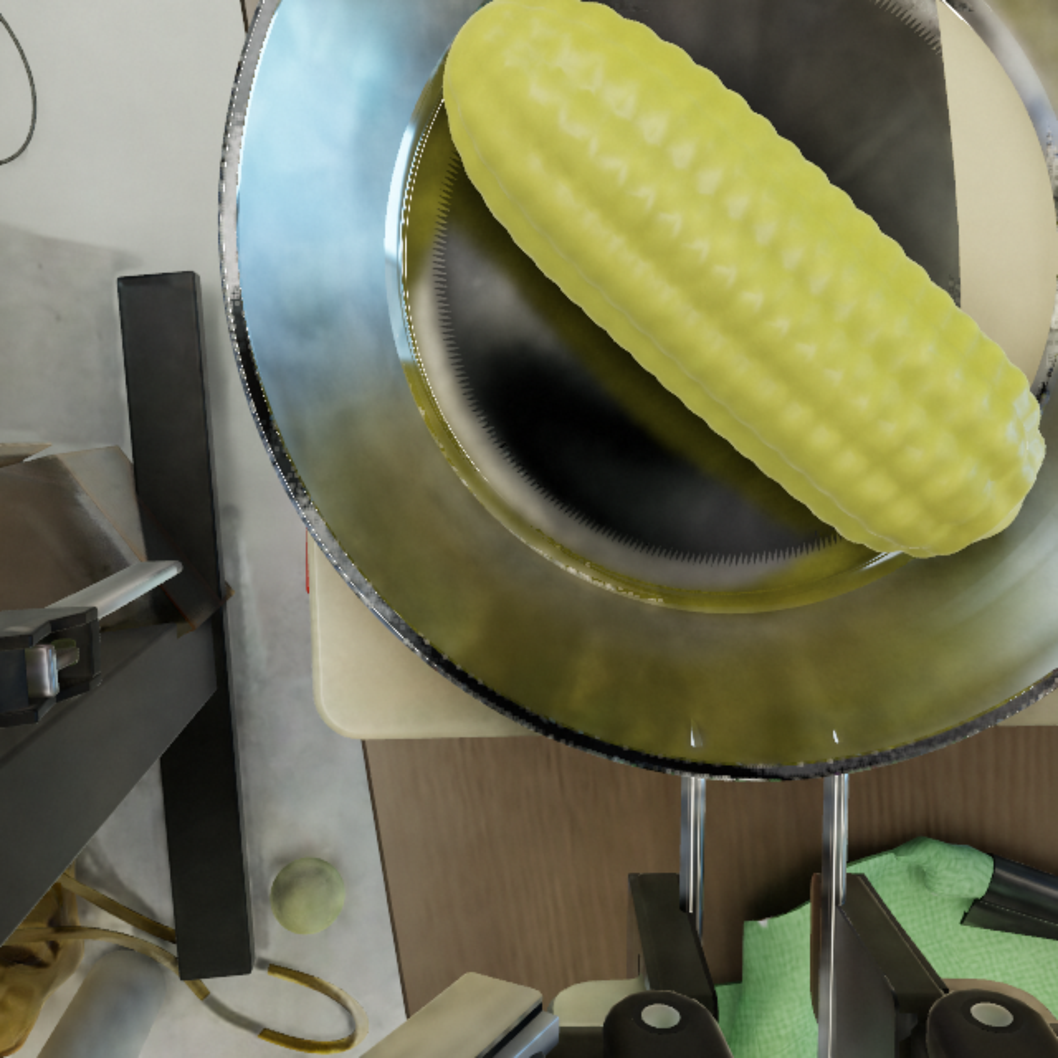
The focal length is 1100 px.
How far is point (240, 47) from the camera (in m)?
0.913
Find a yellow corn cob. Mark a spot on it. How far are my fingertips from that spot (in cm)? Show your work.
Where the fingertips would meet: at (742, 934), depth ~ 16.0 cm
Yellow corn cob: at (534, 133), depth ~ 12.6 cm
Ahead = object depth - fingertip depth = 12.6 - 16.0 = -3.4 cm
Right of the fingertips ~ -3.1 cm
Down from the fingertips ~ -10.4 cm
Total distance = sqrt(ahead**2 + right**2 + down**2) = sqrt((-3.4)**2 + (-3.1)**2 + (-10.4)**2) = 11.4 cm
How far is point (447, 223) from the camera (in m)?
0.154
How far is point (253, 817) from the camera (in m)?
0.992
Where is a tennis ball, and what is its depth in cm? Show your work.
Pixel: (309, 896)
Edge pixels: (269, 895), (345, 895)
Size in pixels = 345 - 269 = 76 px
Real size ~ 6.5 cm
Depth = focal length * real size / size in pixels = 1100 * 6.5 / 76 = 94.1 cm
